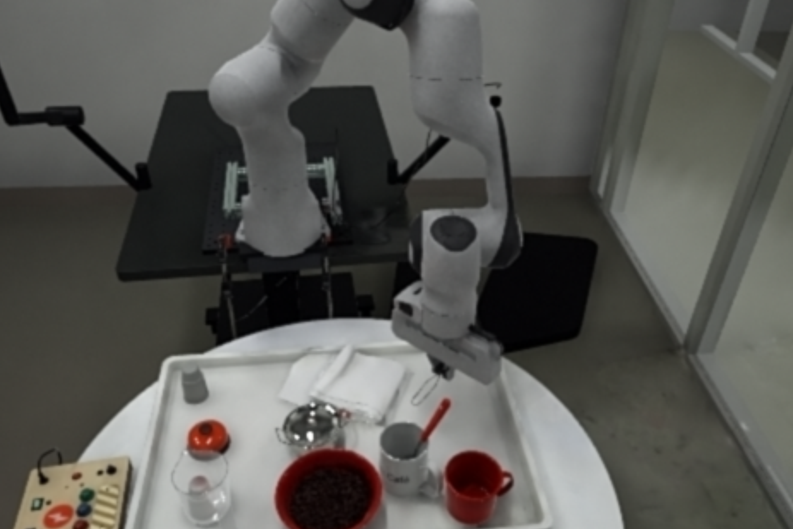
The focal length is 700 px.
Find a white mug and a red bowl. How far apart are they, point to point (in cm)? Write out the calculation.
White mug: pixel (389, 440), depth ≈ 115.3 cm
Red bowl: pixel (297, 473), depth ≈ 111.5 cm
Offset across the image ≈ 15.1 cm
Depth offset = 115.3 - 111.5 = 3.8 cm
Total distance = sqrt(offset across the image^2 + depth offset^2) = sqrt(15.1^2 + 3.8^2) = 15.6 cm
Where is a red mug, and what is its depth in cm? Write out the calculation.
Pixel: (466, 480)
Edge pixels: (450, 514), (492, 457)
Span in pixels = sqrt((492 - 450)^2 + (514 - 457)^2) = 71 px
Real span ≈ 11.0 cm
Depth = focal length * real span / span in pixels = 700 * 11.0 / 71 = 108.5 cm
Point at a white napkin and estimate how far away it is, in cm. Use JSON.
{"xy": [341, 372], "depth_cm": 132.1}
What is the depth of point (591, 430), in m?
2.227
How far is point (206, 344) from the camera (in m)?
2.456
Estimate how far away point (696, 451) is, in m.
2.181
